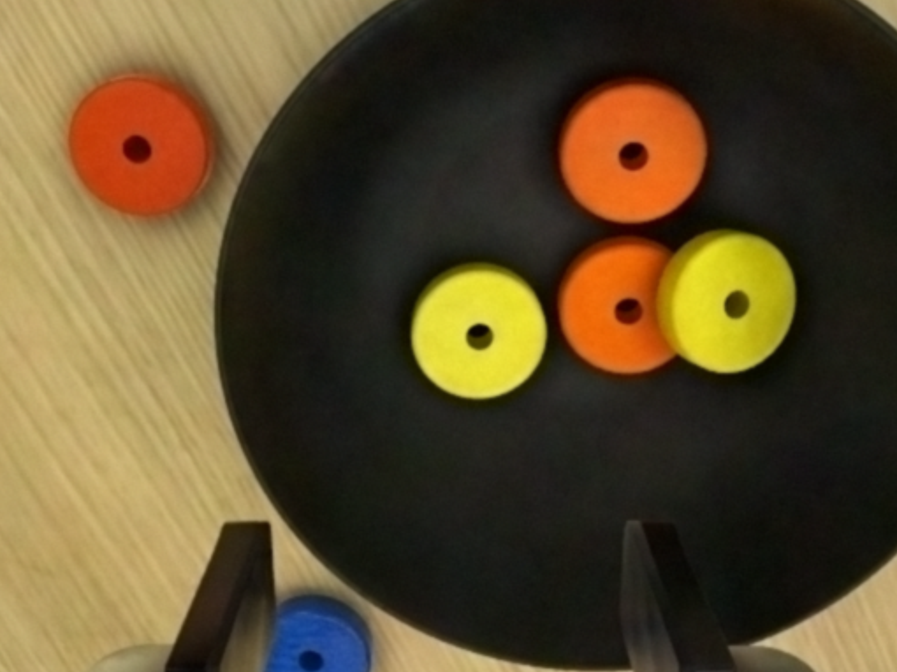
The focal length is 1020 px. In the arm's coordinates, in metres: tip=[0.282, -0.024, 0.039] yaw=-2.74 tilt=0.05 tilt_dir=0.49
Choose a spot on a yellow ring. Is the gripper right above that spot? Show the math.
Yellow ring: at (507, 340)
Spot straight below the gripper: (467, 306)
Gap right in the picture ≈ 0.011 m
Gap up in the picture ≈ -0.010 m
Picture right, in the arm's axes = (cos(yaw), sin(yaw)) = (cos(-2.74), sin(-2.74)) = (-0.920, -0.391)
Picture up, in the arm's axes = (-sin(yaw), cos(yaw)) = (0.391, -0.920)
Move = gap right · picture right + gap up · picture up = 0.011 · (-0.920, -0.391) + (-0.010) · (0.391, -0.920) = (-0.014, 0.005) m
New position = tip + move = (0.282, -0.024) + (-0.014, 0.005) = (0.268, -0.019) m
Length of the move = √((-0.014)² + 0.005²) = 0.015 m
Lined up (within 0.02 m)? 0.015 < 0.02, so yes
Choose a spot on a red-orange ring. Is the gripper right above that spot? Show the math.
Red-orange ring: at (99, 118)
Spot straight below the gripper: (467, 306)
Gap right in the picture ≈ -0.096 m
Gap up in the picture ≈ 0.050 m
Picture right, in the arm's axes = (cos(yaw), sin(yaw)) = (cos(-2.74), sin(-2.74)) = (-0.920, -0.391)
Picture up, in the arm's axes = (-sin(yaw), cos(yaw)) = (0.391, -0.920)
Move = gap right · picture right + gap up · picture up = -0.096 · (-0.920, -0.391) + 0.050 · (0.391, -0.920) = (0.108, -0.008) m
New position = tip + move = (0.282, -0.024) + (0.108, -0.008) = (0.390, -0.032) m
Length of the move = √(0.108² + (-0.008)²) = 0.108 m
Lined up (within 0.02 m)? 0.108 ≥ 0.02, so no
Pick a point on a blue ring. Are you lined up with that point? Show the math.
Blue ring: at (336, 655)
Spot straight below the gripper: (467, 306)
Gap right in the picture ≈ -0.041 m
Gap up in the picture ≈ -0.119 m
Picture right, in the arm's axes = (cos(yaw), sin(yaw)) = (cos(-2.74), sin(-2.74)) = (-0.920, -0.391)
Picture up, in the arm's axes = (-sin(yaw), cos(yaw)) = (0.391, -0.920)
Move = gap right · picture right + gap up · picture up = -0.041 · (-0.920, -0.391) + (-0.119) · (0.391, -0.920) = (-0.009, 0.126) m
New position = tip + move = (0.282, -0.024) + (-0.009, 0.126) = (0.273, 0.102) m
Length of the move = √((-0.009)² + 0.126²) = 0.126 m
Lined up (within 0.02 m)? 0.126 ≥ 0.02, so no
